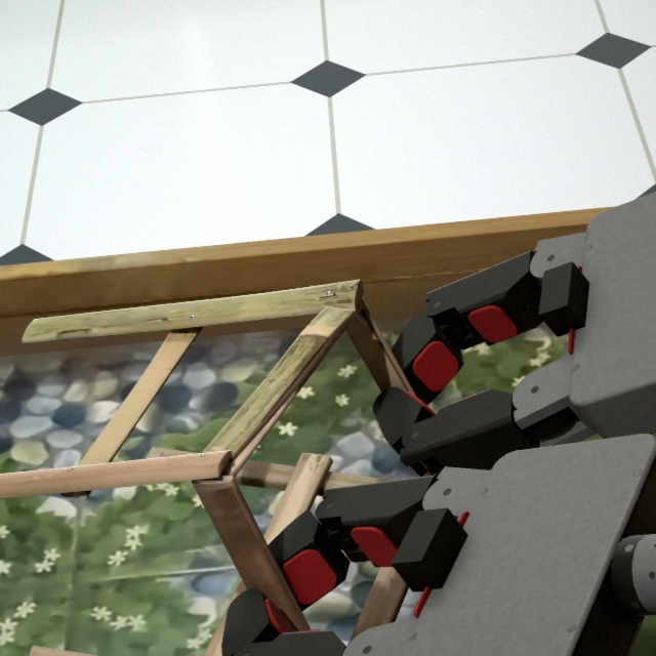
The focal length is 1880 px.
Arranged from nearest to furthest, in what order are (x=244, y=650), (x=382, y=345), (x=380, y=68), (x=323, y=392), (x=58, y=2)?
(x=244, y=650), (x=382, y=345), (x=323, y=392), (x=380, y=68), (x=58, y=2)

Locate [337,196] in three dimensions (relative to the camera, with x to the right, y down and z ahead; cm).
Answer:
(1.2, -16.7, 239.1)

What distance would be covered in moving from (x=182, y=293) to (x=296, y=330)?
5.92 inches

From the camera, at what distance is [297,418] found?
2214mm

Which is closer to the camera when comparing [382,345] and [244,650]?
[244,650]

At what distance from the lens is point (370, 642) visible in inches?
41.33

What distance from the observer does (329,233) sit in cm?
232.5

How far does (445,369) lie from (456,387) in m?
0.89

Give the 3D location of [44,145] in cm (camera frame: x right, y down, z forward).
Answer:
(-38.6, -24.9, 256.2)

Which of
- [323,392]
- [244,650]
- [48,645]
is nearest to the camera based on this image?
[244,650]

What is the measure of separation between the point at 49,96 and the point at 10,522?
2.559ft

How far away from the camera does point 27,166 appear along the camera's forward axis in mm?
2520

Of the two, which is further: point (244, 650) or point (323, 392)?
point (323, 392)

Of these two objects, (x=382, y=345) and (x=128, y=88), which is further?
(x=128, y=88)

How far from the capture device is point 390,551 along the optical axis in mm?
1150

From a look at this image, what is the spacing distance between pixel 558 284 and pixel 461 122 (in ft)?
4.22

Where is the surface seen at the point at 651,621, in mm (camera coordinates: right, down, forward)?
(327, 297, 1903)

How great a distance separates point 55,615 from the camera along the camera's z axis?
198.7cm

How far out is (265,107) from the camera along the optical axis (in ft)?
8.50

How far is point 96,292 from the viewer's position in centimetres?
231.5

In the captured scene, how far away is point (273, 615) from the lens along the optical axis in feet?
3.72

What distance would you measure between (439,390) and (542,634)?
40.2 cm

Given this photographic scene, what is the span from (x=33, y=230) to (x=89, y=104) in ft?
1.04
